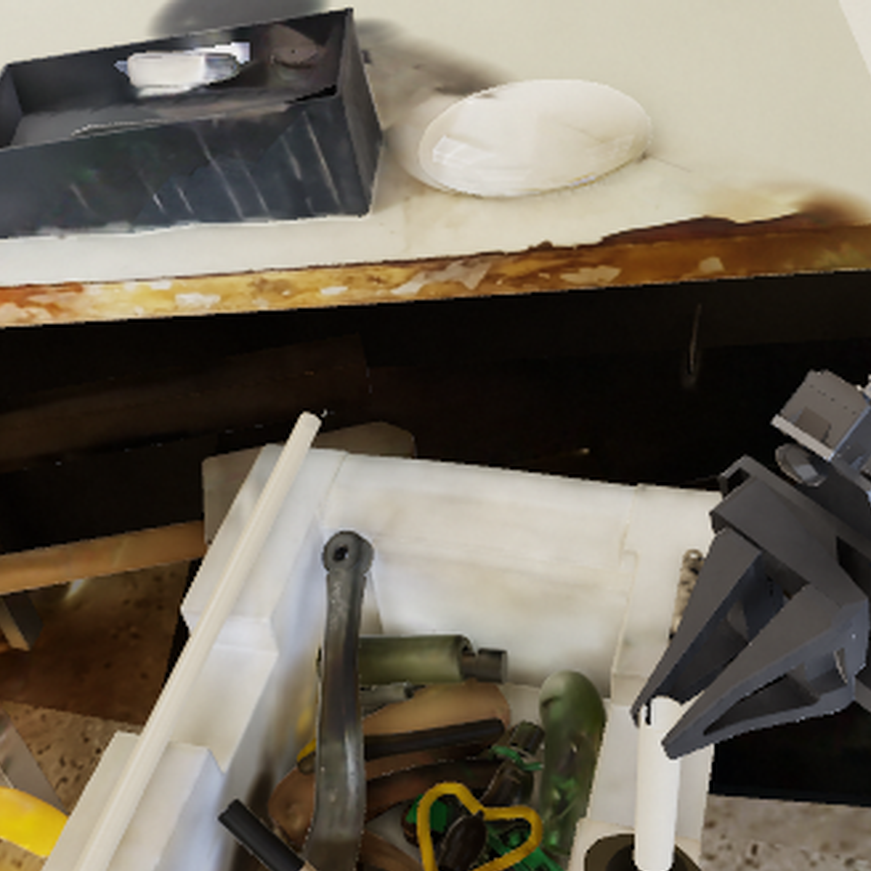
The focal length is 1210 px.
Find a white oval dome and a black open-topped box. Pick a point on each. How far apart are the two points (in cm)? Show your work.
White oval dome: pixel (572, 150), depth ~ 67.8 cm
Black open-topped box: pixel (245, 115), depth ~ 69.9 cm
Offset across the image ~ 18.8 cm
Depth offset = 69.9 - 67.8 = 2.1 cm
Total distance = sqrt(offset across the image**2 + depth offset**2) = sqrt(18.8**2 + 2.1**2) = 18.9 cm
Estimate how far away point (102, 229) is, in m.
0.706
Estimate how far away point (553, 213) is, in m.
0.667
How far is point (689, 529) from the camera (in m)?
0.815
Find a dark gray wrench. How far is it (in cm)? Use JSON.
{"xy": [335, 805], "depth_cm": 79.8}
